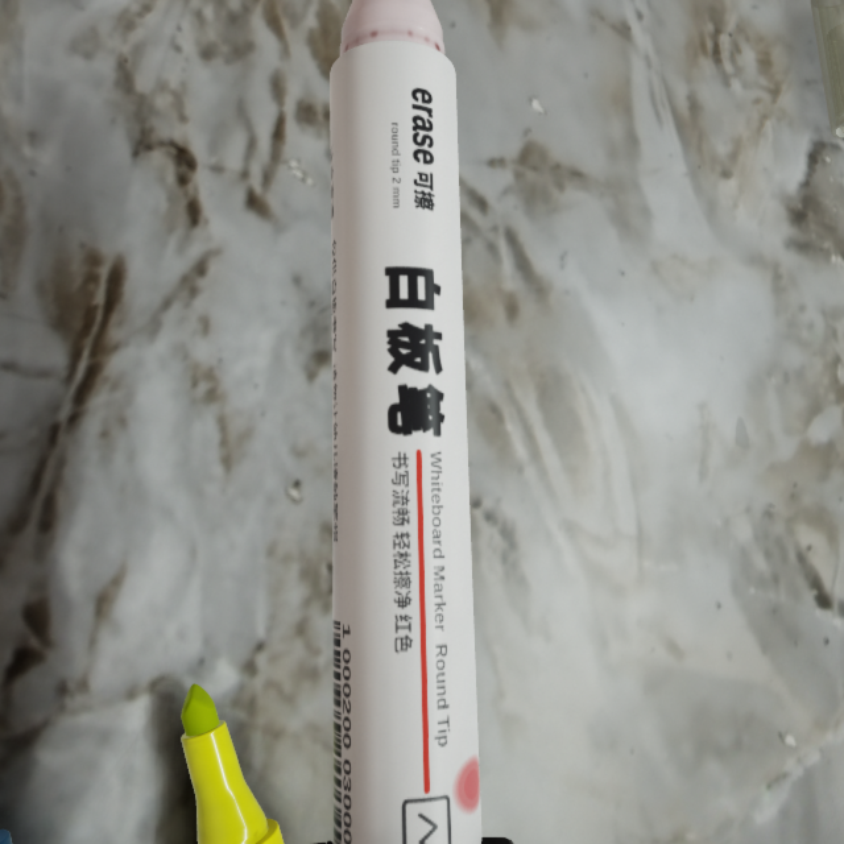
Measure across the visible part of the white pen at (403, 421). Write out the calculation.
Actual size ≈ 1.5 cm
Opposite edges: (332, 422), (466, 421)
Size in pixels = sqrt((466 - 332)^2 + (422 - 421)^2) = 134 px
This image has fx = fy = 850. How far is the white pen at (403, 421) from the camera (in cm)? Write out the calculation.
Depth = focal length * actual size / size in pixels = 850 * 1.5 / 134 = 9.5 cm
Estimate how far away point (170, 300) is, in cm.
15.9
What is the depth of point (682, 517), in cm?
19.0
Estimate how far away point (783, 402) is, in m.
0.204
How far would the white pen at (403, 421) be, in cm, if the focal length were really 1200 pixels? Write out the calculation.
Depth = focal length * actual size / size in pixels = 1200 * 1.5 / 134 = 13.4 cm
